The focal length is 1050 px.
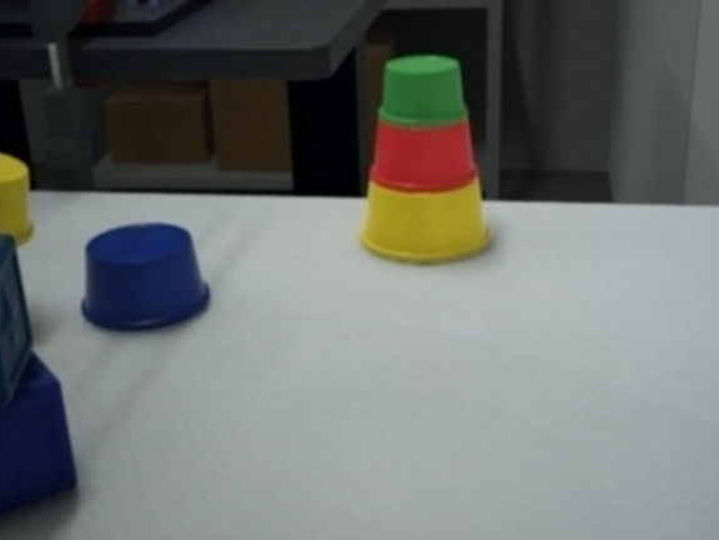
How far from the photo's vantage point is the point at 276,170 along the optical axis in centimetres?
253.5

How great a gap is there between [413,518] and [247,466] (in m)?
0.082

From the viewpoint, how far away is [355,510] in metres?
0.434

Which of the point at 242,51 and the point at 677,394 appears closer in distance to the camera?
the point at 677,394

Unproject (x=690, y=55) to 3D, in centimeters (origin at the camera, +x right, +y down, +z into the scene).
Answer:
(41.4, -26.8, 131.1)

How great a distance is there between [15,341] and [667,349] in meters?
0.326

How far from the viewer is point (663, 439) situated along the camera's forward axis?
18.65 inches

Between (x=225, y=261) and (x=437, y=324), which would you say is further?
(x=225, y=261)

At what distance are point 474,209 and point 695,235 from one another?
14.9 centimetres

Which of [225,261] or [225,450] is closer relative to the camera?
[225,450]

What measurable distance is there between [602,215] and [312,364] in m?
0.278

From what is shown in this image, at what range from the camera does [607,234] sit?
2.289ft

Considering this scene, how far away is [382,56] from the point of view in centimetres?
237.8

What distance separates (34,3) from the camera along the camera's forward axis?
77.0cm

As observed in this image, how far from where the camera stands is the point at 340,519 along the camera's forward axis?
429mm

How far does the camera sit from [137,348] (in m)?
0.574

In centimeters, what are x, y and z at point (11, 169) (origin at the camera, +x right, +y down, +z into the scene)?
(-19.3, -5.6, 57.9)
